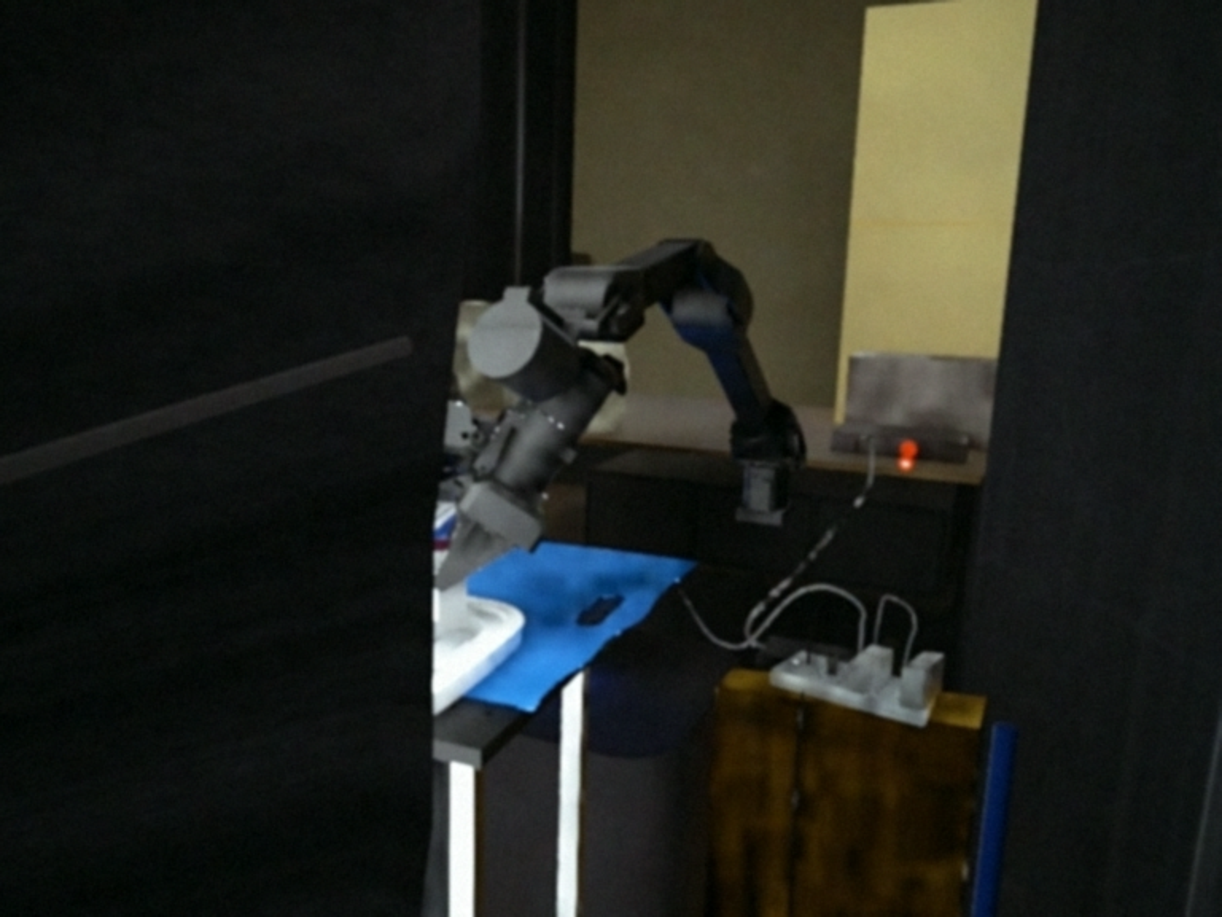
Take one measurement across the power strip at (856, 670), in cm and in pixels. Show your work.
Actual size ≈ 21.9 cm
Edge pixels: (794, 655), (940, 692)
Apparent size = √((940 - 794)² + (692 - 655)²) = 151 px
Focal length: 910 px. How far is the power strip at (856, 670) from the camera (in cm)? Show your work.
Depth = focal length · actual size / apparent size = 910 · 21.9 / 151 = 132.0 cm
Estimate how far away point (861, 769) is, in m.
1.284
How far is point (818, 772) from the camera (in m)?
1.303
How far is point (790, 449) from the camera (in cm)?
112.7
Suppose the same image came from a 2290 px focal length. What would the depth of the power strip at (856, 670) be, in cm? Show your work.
Depth = focal length · actual size / apparent size = 2290 · 21.9 / 151 = 332.1 cm
